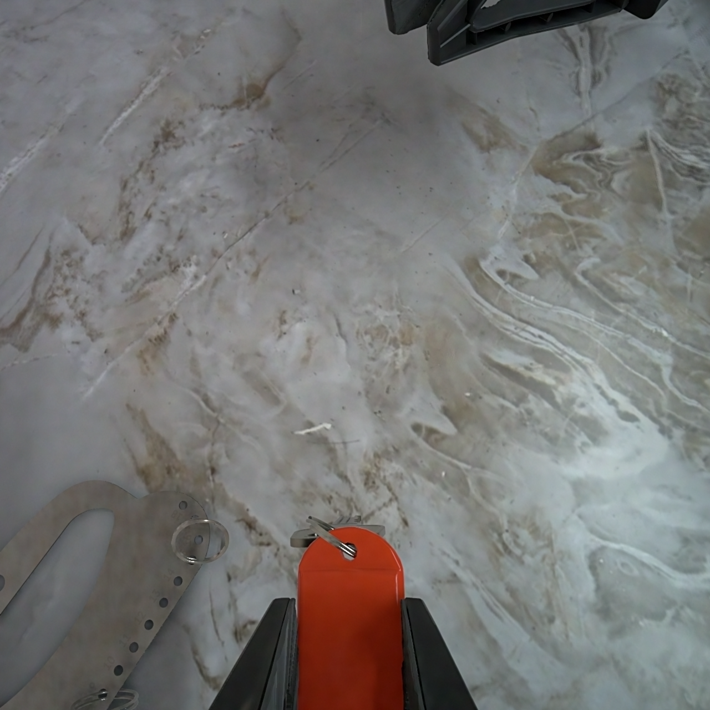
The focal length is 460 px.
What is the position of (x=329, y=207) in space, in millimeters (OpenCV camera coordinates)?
(-14, -83, 260)

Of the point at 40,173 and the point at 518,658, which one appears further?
the point at 40,173

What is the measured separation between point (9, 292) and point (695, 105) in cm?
40.7

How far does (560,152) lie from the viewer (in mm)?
265

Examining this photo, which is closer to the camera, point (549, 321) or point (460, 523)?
point (460, 523)

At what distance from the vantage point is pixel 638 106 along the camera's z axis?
0.894ft

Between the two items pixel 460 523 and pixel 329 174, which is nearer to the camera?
pixel 460 523

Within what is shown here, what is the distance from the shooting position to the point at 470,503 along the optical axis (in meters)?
0.209

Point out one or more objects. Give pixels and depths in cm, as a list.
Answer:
- grey key holder [158,542]: 20.7 cm

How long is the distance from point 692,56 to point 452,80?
0.484ft

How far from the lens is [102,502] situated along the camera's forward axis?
0.213m

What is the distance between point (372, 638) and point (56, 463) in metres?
0.199

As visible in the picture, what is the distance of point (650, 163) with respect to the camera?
26.0 centimetres

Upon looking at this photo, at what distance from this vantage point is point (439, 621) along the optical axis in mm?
195

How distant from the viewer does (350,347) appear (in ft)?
0.767

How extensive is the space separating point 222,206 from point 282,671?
0.243 metres

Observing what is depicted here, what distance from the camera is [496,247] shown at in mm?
248

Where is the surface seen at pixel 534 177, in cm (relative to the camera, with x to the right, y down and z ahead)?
(10.2, -10.0, 26.0)
